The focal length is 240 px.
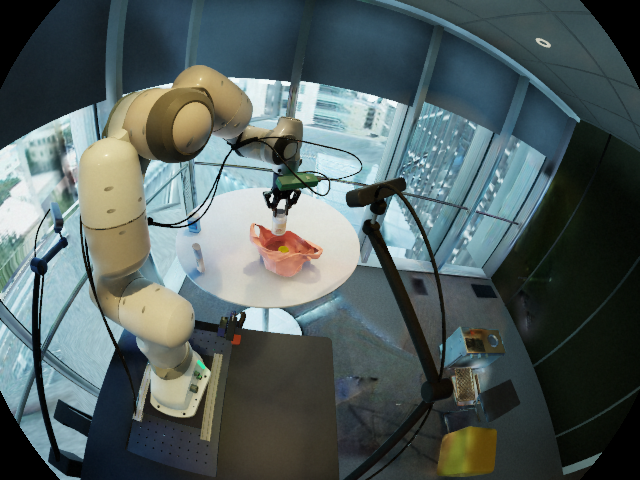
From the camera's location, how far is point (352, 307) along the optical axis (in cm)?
220.4

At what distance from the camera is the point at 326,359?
0.726m

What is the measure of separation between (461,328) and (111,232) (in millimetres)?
2254

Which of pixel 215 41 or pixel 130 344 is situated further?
pixel 215 41

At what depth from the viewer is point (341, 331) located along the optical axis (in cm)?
197.9

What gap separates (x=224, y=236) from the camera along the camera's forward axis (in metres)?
1.077

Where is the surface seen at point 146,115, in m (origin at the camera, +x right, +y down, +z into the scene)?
(-0.217, -0.156, 0.222)

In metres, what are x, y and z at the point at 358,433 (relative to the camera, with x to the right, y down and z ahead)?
(0.267, 1.341, 1.304)

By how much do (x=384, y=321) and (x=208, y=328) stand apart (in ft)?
5.817

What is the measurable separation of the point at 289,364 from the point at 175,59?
6.731 feet

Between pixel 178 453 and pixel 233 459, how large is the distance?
0.150 metres

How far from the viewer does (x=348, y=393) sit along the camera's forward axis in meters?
1.547

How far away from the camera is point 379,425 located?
136.1cm

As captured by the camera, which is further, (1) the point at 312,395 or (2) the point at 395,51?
(2) the point at 395,51

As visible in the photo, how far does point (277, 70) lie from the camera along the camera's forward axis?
5.100 feet

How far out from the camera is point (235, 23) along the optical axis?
1.272 metres

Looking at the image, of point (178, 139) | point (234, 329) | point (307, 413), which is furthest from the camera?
point (234, 329)
